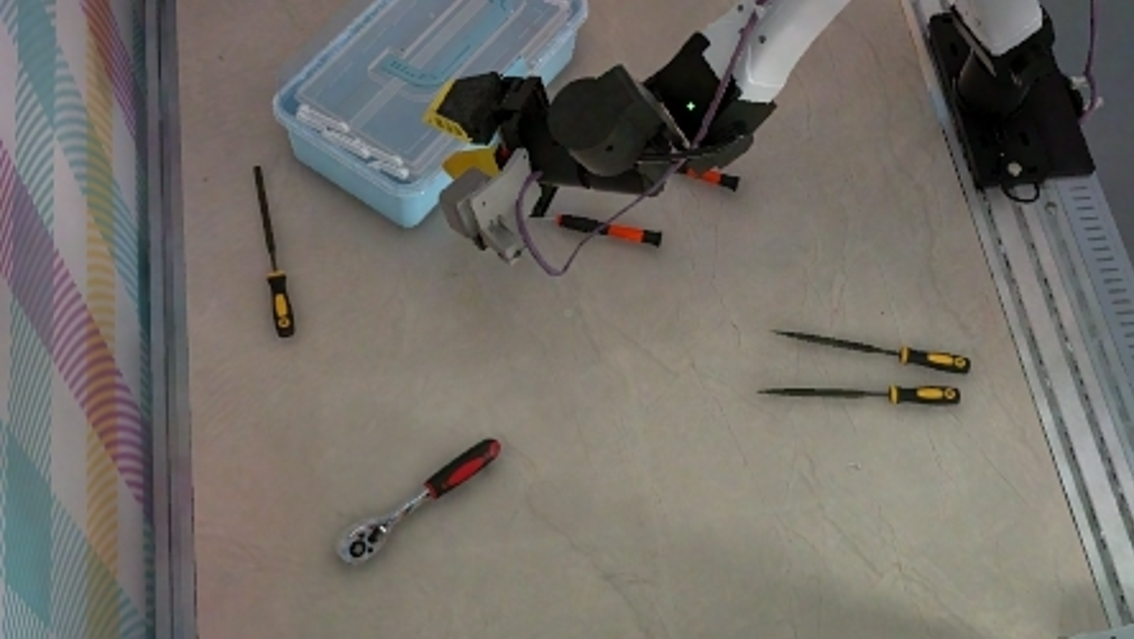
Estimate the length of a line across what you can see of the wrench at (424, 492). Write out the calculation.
Physical size ≈ 15.1 cm
Edge pixels: (340, 556), (495, 439)
Apparent size = √((495 − 340)² + (556 − 439)²) = 194 px
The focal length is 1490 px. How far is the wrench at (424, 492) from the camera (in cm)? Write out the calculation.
Distance from the camera = focal length × physical size / apparent size = 1490 × 15.1 / 194 = 116.0 cm
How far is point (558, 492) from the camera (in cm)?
119.8
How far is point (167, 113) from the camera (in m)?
1.385
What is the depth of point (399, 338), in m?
1.254
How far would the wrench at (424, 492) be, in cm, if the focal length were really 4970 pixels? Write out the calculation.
Distance from the camera = focal length × physical size / apparent size = 4970 × 15.1 / 194 = 386.8 cm
